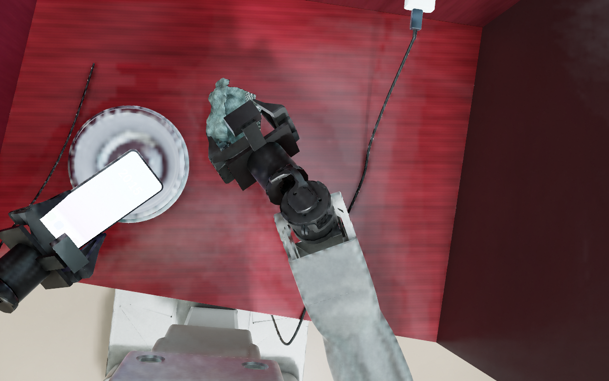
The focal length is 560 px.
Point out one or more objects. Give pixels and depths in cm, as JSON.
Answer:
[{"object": "black charger cable", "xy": [400, 69], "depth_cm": 85.6}, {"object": "bowl", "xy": [150, 216], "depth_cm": 89.7}, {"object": "black phone cable", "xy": [72, 127], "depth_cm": 90.2}, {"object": "usb plug", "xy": [415, 25], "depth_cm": 83.0}]

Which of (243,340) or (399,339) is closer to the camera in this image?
(243,340)

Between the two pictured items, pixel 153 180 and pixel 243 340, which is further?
pixel 243 340

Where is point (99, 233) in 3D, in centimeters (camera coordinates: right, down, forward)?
(-30.0, 6.2, 82.3)

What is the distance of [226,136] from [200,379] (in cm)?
35.9

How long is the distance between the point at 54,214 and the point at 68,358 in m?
1.015

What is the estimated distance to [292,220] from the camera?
693 mm

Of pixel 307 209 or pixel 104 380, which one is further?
pixel 104 380

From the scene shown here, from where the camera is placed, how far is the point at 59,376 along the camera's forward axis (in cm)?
163.3

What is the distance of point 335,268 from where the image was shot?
70.5cm

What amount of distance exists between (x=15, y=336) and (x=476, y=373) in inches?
55.36

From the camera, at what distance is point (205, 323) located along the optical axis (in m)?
1.256

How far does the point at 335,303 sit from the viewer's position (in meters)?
0.710

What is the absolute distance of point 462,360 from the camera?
1.798 meters

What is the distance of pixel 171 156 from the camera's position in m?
0.929

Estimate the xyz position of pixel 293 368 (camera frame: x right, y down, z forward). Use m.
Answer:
(-0.028, 0.466, 1.470)

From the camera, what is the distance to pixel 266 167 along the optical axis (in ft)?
2.467

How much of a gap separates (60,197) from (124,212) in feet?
0.305
